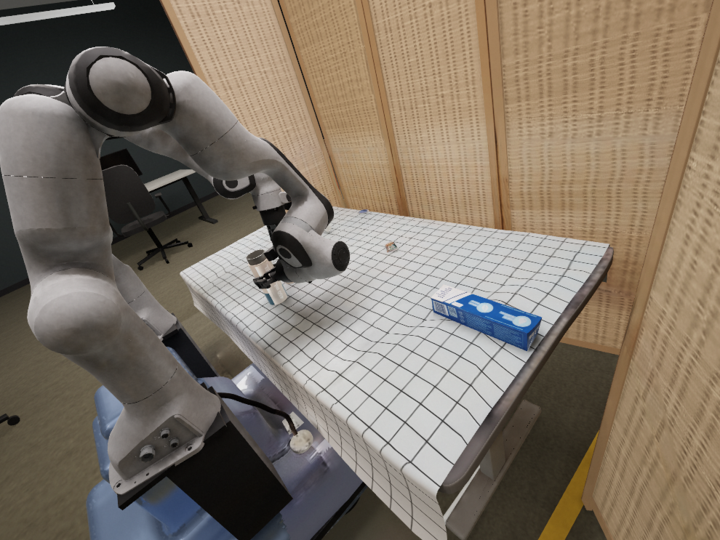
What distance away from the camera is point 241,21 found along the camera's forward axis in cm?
145.1

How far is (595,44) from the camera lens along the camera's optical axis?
864mm

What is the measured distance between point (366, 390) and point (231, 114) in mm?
570

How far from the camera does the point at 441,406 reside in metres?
0.580

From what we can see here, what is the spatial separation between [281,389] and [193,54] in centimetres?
134.1

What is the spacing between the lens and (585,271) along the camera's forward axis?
757mm

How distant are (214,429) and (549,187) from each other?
118.9 centimetres

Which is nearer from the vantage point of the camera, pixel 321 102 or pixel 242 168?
pixel 242 168

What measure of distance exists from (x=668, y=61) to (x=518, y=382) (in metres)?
0.870

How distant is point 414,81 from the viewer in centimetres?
124.7

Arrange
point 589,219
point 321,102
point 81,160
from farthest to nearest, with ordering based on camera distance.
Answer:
point 321,102 > point 589,219 > point 81,160

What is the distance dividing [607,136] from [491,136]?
12.89 inches

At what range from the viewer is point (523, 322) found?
0.632 m

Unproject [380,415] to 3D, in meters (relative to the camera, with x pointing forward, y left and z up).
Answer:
(0.601, -0.037, -0.262)

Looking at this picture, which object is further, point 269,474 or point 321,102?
point 321,102

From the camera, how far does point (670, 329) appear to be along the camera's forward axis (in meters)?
0.548

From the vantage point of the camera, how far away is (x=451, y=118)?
1214mm

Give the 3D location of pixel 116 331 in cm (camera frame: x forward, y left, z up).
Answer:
(50.0, 35.8, -9.1)

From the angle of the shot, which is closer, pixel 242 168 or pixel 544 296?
pixel 242 168

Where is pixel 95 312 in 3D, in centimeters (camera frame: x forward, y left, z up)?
(46.7, 36.4, -5.9)

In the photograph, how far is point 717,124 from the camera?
16.75 inches

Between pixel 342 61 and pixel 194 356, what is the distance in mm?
1317

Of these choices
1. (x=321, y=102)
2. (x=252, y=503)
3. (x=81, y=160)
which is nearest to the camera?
(x=81, y=160)
